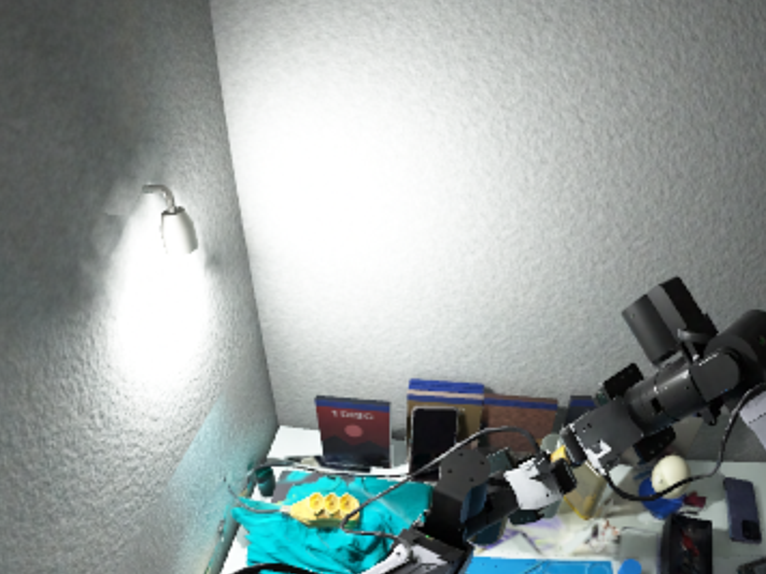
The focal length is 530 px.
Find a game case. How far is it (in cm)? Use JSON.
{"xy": [371, 443], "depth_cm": 97.1}
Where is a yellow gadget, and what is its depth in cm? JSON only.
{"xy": [313, 514], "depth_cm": 76.1}
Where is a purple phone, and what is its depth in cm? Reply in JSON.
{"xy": [739, 523], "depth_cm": 74.1}
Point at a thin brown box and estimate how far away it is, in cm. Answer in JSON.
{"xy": [467, 413], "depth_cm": 91.2}
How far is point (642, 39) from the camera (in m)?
0.53
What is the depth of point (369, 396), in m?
1.02
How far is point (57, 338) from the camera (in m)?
0.47
